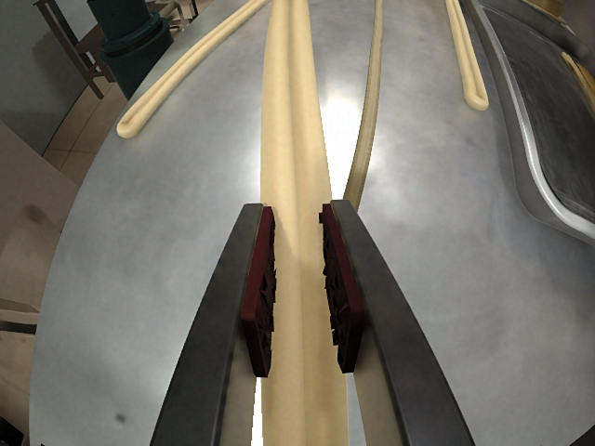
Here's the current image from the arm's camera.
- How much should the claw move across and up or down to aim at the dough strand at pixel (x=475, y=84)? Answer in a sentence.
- 17 centimeters right and 6 centimeters up should do it.
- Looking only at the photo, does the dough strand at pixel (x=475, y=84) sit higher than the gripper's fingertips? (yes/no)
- Yes.
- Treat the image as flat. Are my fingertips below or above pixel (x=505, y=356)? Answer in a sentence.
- The fingertips appear above pixel (x=505, y=356) in the image.
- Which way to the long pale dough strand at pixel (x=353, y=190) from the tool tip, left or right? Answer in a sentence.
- I'd say right.
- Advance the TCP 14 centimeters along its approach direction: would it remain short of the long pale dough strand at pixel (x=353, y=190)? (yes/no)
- No.
